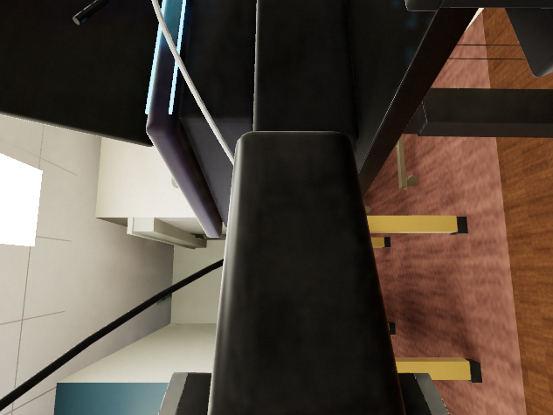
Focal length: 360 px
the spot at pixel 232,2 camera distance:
35 centimeters
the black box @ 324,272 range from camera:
11 centimeters
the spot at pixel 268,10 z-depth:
30 centimeters
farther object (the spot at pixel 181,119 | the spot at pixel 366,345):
the spot at pixel 181,119
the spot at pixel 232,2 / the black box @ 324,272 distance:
33 centimeters
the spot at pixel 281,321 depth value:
10 centimeters
